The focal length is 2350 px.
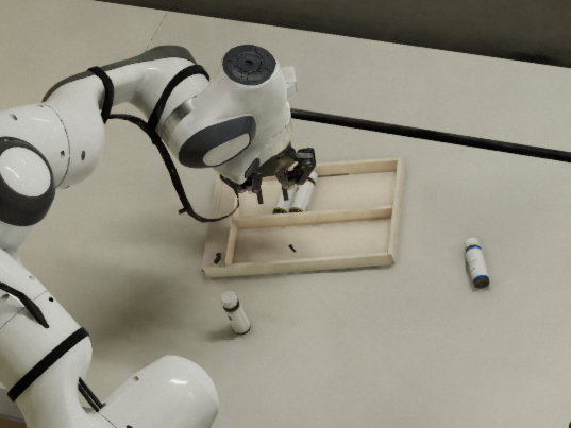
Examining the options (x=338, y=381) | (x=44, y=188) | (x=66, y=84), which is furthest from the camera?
(x=338, y=381)

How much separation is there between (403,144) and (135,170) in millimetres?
424

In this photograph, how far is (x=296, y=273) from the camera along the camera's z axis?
11.178 feet

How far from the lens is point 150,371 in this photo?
9.033 feet

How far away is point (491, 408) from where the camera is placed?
10.397 ft

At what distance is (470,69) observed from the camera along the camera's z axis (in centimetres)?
356.2

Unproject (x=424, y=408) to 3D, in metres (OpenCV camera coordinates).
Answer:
(0.190, 0.265, 3.199)

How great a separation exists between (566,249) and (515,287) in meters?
0.09

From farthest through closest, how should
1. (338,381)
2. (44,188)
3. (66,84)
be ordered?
(338,381) > (66,84) > (44,188)

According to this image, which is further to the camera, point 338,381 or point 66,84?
point 338,381

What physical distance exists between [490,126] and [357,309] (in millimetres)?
364

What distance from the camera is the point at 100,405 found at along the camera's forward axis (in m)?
2.74

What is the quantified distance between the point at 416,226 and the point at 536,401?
371 mm

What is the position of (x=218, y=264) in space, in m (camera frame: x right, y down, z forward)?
(-0.097, 0.074, 3.421)

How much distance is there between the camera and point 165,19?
3.81 m

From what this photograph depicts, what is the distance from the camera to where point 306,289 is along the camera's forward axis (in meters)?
3.38

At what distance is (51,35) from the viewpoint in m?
3.86

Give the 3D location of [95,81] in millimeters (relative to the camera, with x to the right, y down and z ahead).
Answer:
(-245, -171, 3033)

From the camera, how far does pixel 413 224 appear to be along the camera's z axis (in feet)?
11.17

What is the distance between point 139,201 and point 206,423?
870 millimetres

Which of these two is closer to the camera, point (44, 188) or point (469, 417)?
point (44, 188)

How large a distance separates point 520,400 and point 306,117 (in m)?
0.67
